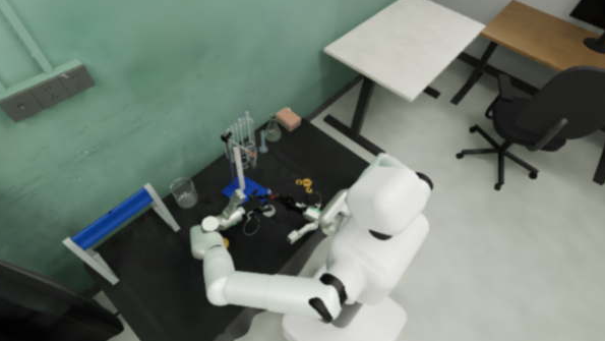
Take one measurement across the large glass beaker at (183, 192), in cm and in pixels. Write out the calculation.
True size: about 13.0 cm
Edge pixels: (177, 179), (191, 206)
Size in pixels = sqrt((191 - 177)^2 + (206 - 179)^2) = 30 px
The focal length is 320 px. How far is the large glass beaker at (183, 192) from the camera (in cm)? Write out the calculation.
Depth = focal length * true size / size in pixels = 320 * 13.0 / 30 = 138.7 cm
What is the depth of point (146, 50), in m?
1.230
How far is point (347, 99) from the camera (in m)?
2.978
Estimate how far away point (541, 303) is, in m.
2.015
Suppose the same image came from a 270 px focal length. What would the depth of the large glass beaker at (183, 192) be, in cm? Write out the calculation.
Depth = focal length * true size / size in pixels = 270 * 13.0 / 30 = 117.0 cm
